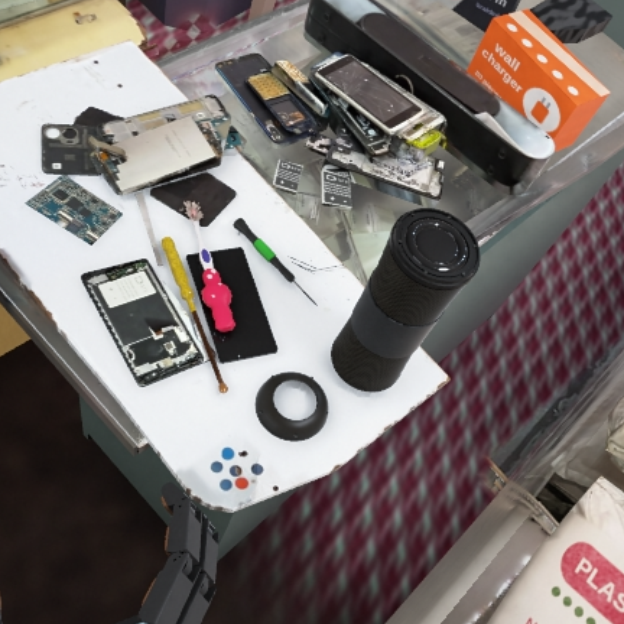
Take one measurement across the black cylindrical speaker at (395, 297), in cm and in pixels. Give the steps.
Physical span: about 8.0 cm
Edges: (366, 282), (438, 319)
Span in pixels = sqrt((438 - 366)^2 + (319 - 282)^2) = 81 px
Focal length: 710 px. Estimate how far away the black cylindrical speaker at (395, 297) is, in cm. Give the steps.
Depth = focal length * physical span / span in pixels = 710 * 8.0 / 81 = 70.1 cm
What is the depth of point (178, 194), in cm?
88.5
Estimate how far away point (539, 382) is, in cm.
233.5
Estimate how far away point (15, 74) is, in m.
1.313
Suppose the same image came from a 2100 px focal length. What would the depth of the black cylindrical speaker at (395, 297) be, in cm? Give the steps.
Depth = focal length * physical span / span in pixels = 2100 * 8.0 / 81 = 207.4 cm
